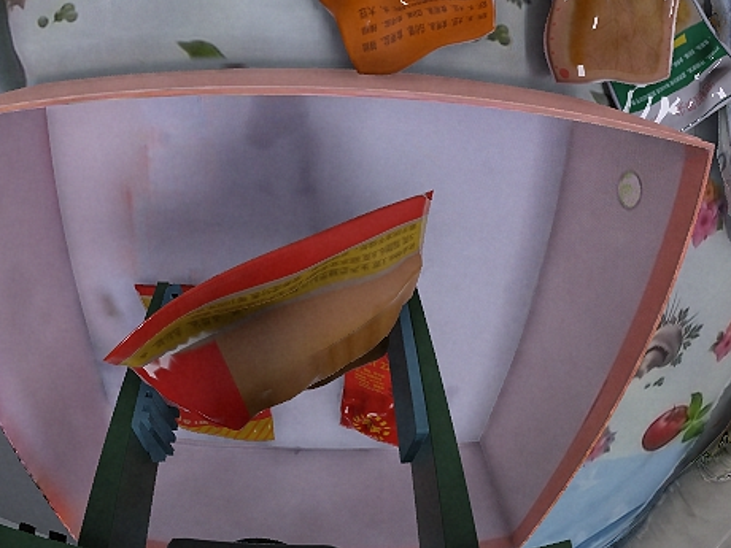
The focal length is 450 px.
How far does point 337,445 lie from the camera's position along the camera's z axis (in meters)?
0.350

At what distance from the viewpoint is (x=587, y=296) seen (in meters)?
0.230

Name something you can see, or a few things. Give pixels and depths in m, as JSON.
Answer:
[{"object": "red clear packet", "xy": [620, 11], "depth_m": 0.176}, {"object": "red yellow packet", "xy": [323, 328], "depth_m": 0.106}]

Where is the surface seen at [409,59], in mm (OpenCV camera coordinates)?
(21, -94, 182)

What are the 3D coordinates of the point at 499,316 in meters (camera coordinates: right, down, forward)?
(0.093, 0.030, 0.299)

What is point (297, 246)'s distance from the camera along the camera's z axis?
0.091 meters

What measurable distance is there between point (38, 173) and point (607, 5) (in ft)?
1.048

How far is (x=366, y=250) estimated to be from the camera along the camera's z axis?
0.349 ft

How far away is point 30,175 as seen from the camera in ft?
0.634

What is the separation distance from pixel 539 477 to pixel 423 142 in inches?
8.80

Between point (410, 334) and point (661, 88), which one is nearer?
point (410, 334)

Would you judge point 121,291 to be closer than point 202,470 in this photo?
Yes

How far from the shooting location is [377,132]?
0.231 meters

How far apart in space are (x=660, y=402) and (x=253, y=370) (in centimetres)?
43.6

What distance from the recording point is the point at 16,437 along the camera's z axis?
18.2 centimetres

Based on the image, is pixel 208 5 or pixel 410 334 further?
pixel 208 5

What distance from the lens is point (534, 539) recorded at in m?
0.480

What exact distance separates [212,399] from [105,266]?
0.206 m
